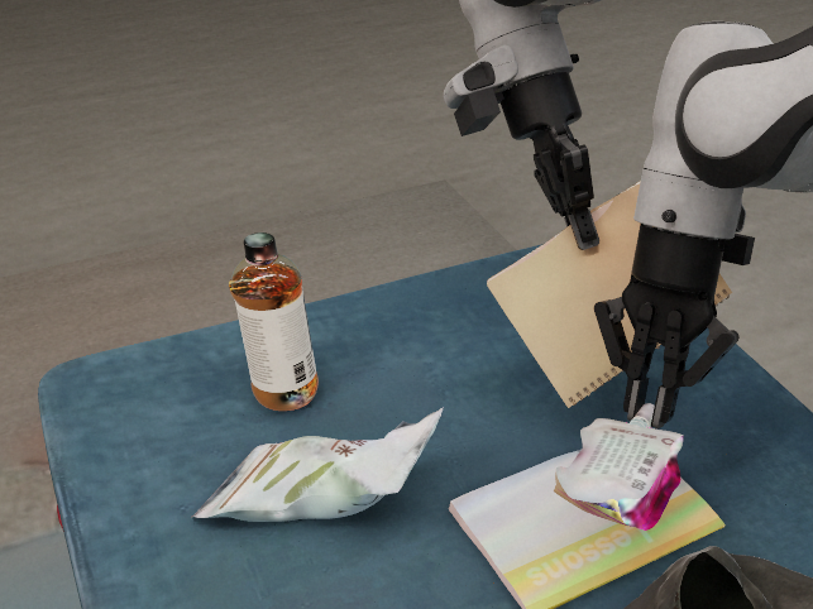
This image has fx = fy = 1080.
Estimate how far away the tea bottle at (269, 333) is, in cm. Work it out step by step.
Physical size ≈ 6.5 cm
Edges: (242, 338), (309, 327)
Apparent size = √((309 − 242)² + (338 − 327)²) = 68 px
Distance from the camera = focal length × physical size / apparent size = 1080 × 6.5 / 68 = 103.2 cm
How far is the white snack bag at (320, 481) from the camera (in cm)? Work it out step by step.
Physical size ≈ 7.9 cm
Edges: (311, 435), (329, 519)
Apparent size = √((329 − 311)² + (519 − 435)²) = 86 px
Distance from the camera = focal length × physical size / apparent size = 1080 × 7.9 / 86 = 99.2 cm
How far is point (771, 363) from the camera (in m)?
2.48
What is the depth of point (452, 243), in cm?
289.6
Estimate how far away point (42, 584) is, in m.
1.86
